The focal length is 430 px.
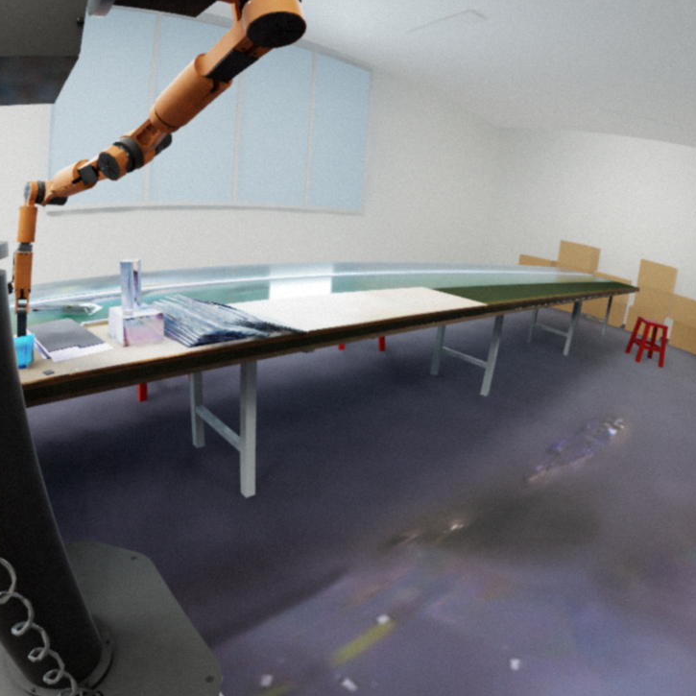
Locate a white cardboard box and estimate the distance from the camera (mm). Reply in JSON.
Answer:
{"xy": [152, 326], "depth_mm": 865}

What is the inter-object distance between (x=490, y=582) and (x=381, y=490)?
23.65 inches

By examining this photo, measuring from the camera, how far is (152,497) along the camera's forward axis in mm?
1441

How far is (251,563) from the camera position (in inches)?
48.00

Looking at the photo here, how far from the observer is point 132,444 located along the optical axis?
176.0 cm

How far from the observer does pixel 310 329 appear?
3.546 feet

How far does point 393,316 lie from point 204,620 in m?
1.042

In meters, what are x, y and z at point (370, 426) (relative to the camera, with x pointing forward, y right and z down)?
(2.208, 0.116, 0.403)

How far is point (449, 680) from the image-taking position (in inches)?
34.23

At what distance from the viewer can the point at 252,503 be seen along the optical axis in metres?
1.509

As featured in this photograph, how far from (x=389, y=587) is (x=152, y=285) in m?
1.368

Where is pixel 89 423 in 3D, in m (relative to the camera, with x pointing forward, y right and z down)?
(1.870, -1.282, 0.369)

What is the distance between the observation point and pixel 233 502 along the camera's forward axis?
1.498 meters

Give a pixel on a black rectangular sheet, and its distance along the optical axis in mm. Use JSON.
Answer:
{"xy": [54, 335], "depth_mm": 853}

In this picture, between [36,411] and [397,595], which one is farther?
[36,411]

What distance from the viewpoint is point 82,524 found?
121.8 centimetres

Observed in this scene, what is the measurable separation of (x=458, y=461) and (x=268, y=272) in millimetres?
1268

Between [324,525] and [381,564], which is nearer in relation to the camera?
[381,564]
